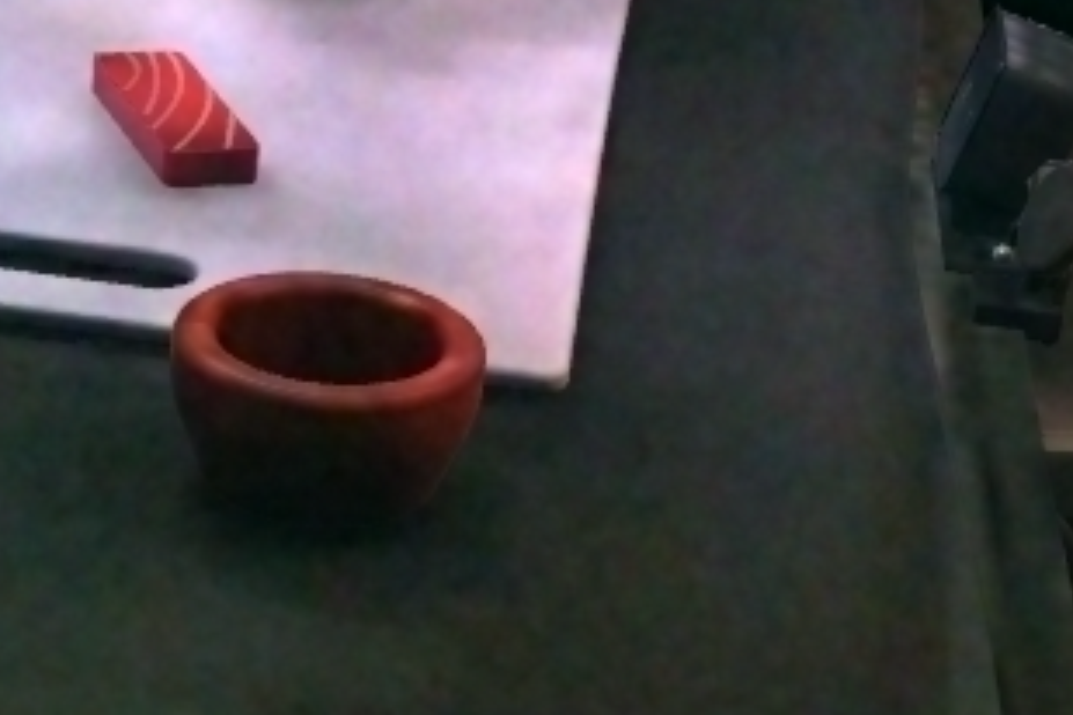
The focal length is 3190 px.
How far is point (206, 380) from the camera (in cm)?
67.8
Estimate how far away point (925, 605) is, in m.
0.696
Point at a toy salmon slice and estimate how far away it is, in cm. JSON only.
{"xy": [168, 85], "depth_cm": 87.8}
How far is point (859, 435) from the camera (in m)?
0.771
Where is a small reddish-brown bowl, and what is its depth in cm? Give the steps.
Pixel: (345, 404)
Opposite edges: (174, 399), (481, 399)
Size in pixels = 481 - 174 = 307 px
Physical size ≈ 6.6 cm
Depth = focal length * physical size / size in pixels = 3190 * 6.6 / 307 = 68.6 cm
